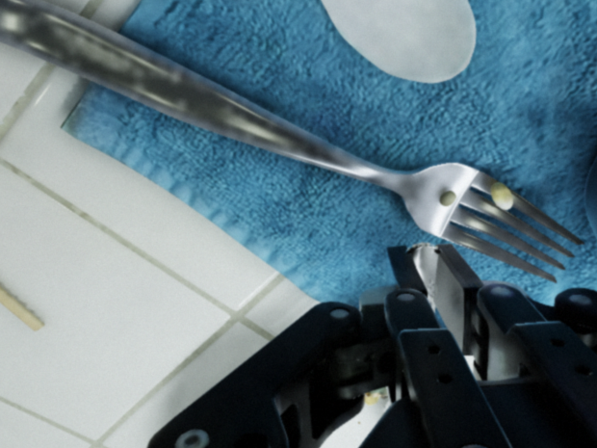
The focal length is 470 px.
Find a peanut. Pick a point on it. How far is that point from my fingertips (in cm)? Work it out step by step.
Where the fingertips would meet: pixel (419, 271), depth ≈ 17.0 cm
Peanut: pixel (506, 197), depth ≈ 16.8 cm
Forward = object depth − fingertip depth = 16.8 − 17.0 = -0.2 cm
Right of the fingertips ≈ 3.1 cm
Down from the fingertips ≈ -2.7 cm
Total distance = √(forward² + right² + down²) = √((-0.2)² + 3.1² + (-2.7)²) = 4.1 cm
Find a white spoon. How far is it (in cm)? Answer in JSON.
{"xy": [374, 0], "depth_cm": 14.5}
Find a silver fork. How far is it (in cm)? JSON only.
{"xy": [23, 16], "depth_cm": 14.0}
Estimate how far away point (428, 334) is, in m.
0.10
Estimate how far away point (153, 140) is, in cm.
16.2
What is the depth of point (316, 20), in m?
0.15
